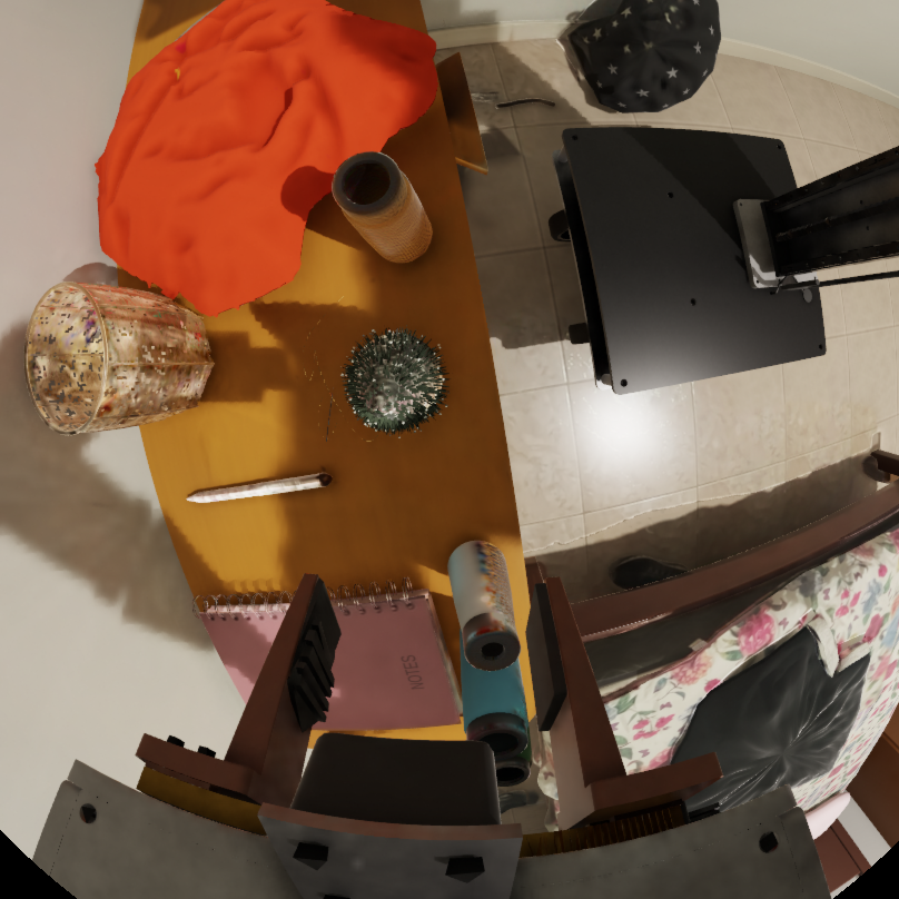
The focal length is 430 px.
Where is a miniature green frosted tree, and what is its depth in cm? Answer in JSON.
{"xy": [388, 402], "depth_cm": 14.5}
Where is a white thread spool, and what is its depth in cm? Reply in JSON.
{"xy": [494, 628], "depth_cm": 19.8}
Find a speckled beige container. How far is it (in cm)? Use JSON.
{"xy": [174, 368], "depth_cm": 23.3}
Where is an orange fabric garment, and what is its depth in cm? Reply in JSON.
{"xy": [245, 151], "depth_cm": 21.8}
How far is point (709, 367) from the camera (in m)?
0.67
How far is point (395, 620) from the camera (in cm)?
29.5
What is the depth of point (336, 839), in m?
0.03
